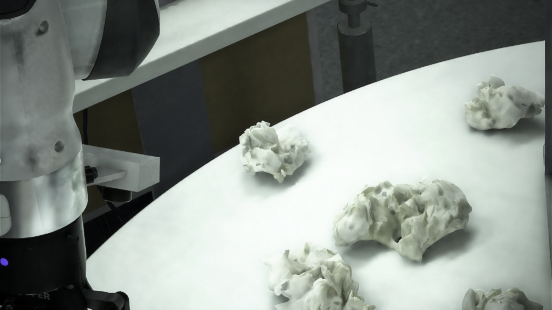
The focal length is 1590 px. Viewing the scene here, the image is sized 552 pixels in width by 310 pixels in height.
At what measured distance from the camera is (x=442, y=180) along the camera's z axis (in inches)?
54.38

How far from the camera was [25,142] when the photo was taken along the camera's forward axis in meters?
1.044

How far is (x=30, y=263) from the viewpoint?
3.591 feet

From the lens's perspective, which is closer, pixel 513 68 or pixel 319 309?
pixel 319 309

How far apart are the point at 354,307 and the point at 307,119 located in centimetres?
27.4

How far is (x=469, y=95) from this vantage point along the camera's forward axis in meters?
1.510

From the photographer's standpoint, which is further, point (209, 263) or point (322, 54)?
point (322, 54)

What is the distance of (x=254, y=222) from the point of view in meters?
1.404

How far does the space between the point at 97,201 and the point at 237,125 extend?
0.626 feet

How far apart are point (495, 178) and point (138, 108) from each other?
412mm

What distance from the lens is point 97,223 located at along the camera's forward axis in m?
2.055

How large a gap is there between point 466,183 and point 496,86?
0.115 meters

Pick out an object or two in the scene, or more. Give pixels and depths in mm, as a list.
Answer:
- paper wad [384,208]: 1367 mm

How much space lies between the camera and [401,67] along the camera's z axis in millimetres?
2715

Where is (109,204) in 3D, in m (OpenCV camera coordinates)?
(-0.170, 0.050, 1.622)

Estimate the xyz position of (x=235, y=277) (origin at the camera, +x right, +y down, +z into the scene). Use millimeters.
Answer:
(-35, 105, 1353)

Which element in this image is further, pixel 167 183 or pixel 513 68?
pixel 167 183

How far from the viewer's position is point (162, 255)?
1384 millimetres
